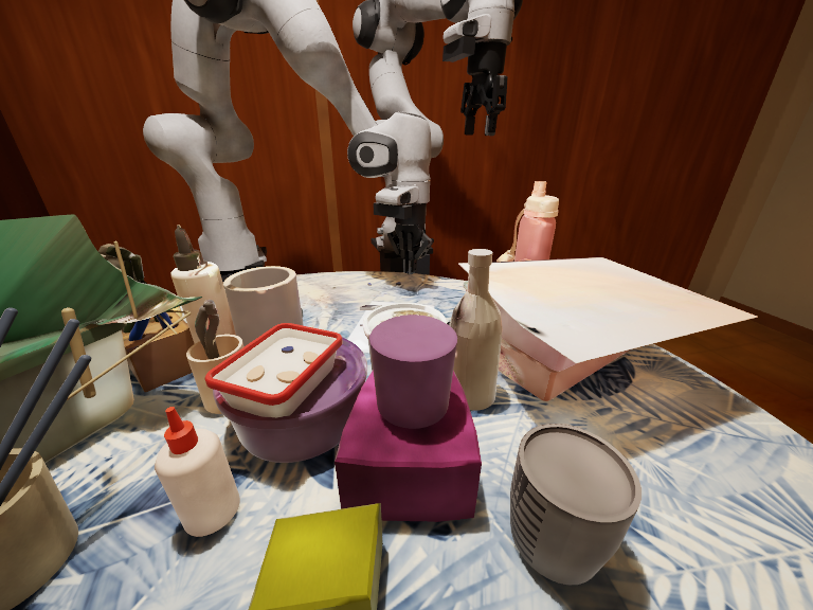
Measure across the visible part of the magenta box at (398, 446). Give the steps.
Real span ≈ 13.0 cm
Opposite edges: (338, 446), (479, 446)
Apparent span = 479 - 338 = 141 px
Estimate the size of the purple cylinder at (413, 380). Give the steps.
Real span ≈ 11.1 cm
Opposite edges: (413, 314), (413, 428)
Apparent span = 428 - 314 = 114 px
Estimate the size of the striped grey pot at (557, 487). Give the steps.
Real span ≈ 12.2 cm
Opposite edges: (533, 567), (598, 436)
Apparent span = √((598 - 533)² + (567 - 436)²) = 146 px
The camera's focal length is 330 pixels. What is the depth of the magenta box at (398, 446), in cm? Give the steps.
Depth = focal length × real span / apparent span = 330 × 13.0 / 141 = 30.4 cm
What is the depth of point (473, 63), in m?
0.655
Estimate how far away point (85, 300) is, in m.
0.364
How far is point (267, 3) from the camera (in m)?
0.596
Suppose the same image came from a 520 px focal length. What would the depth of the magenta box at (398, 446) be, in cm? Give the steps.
Depth = focal length × real span / apparent span = 520 × 13.0 / 141 = 47.9 cm
